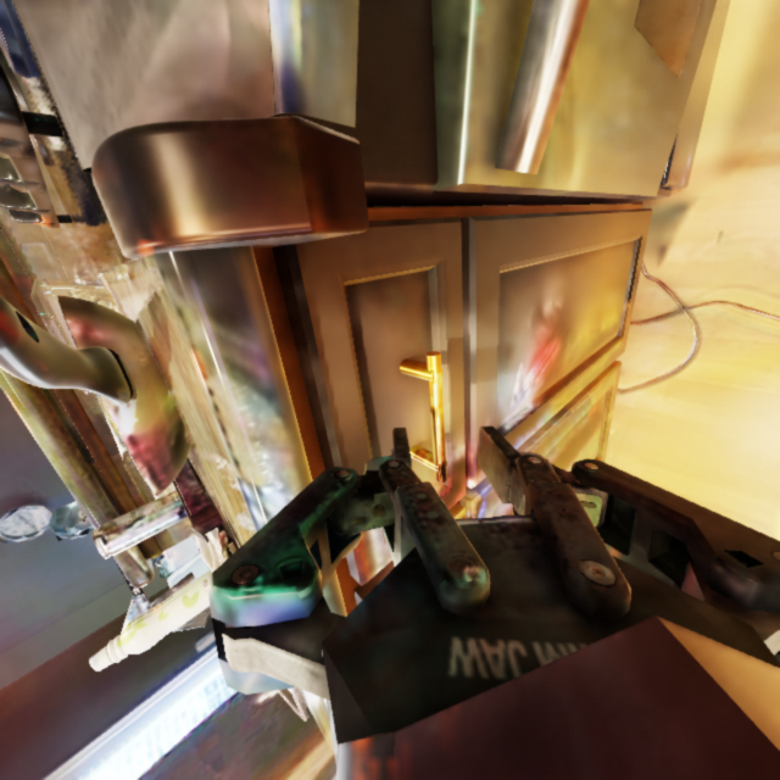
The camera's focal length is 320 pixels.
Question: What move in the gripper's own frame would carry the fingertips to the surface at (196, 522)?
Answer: left: 24 centimeters, down: 17 centimeters and forward: 16 centimeters

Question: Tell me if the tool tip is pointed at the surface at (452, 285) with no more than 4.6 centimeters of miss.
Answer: no

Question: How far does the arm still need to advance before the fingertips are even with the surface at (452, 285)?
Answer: 11 centimeters

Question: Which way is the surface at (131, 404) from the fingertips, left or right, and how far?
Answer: left: 22 centimeters

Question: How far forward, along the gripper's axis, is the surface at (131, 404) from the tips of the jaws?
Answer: 8 centimeters

